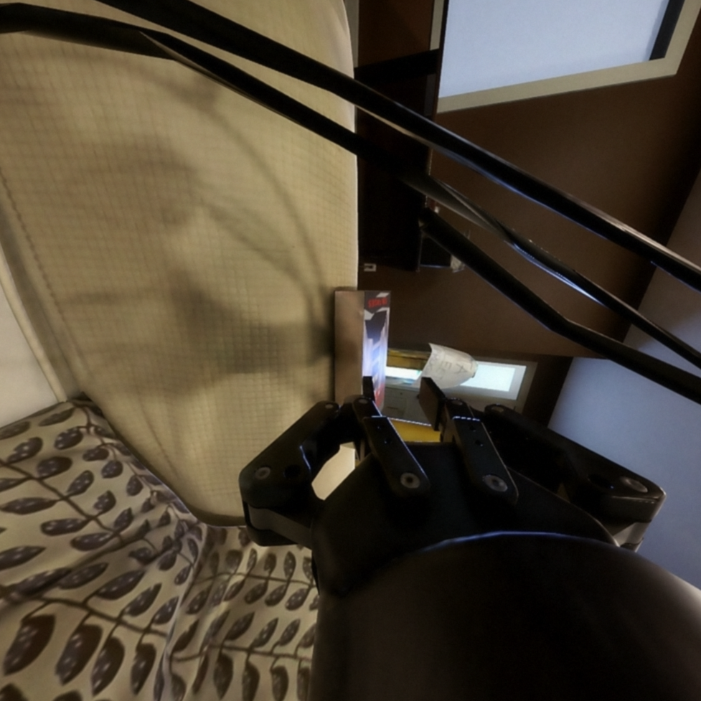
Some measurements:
Give the depth of the white curved shell near (452, 367) relative to the camera. -> Roughly 98.0 centimetres.
Give the depth of pixel (345, 361) relative to the camera. -> Roughly 22.3 centimetres.
Give the depth of pixel (222, 243) relative to the camera. -> Roughly 16.4 centimetres.
Give the depth of pixel (462, 362) relative to the camera. -> Roughly 96.6 centimetres.
Give the depth of pixel (346, 400) relative to the camera. -> Roughly 13.3 centimetres.
Give the depth of pixel (329, 237) relative to the camera. -> Roughly 20.2 centimetres.
How much is the distance from the white curved shell near (452, 367) to pixel (462, 362)? -> Roughly 4.5 centimetres.
